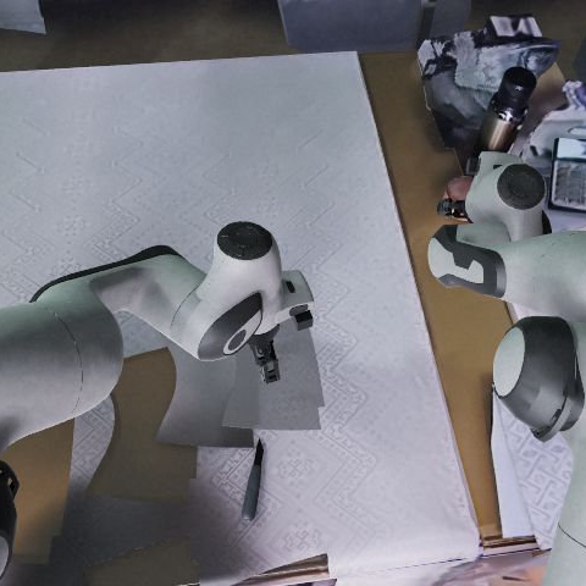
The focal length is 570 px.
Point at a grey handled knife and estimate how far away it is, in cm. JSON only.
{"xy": [248, 499], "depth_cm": 89.2}
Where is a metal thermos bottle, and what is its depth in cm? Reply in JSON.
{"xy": [492, 134], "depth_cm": 117.1}
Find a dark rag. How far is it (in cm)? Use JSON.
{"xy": [448, 134], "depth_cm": 132.1}
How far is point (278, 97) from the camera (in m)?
1.394
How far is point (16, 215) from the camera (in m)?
1.191
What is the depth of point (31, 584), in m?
0.842
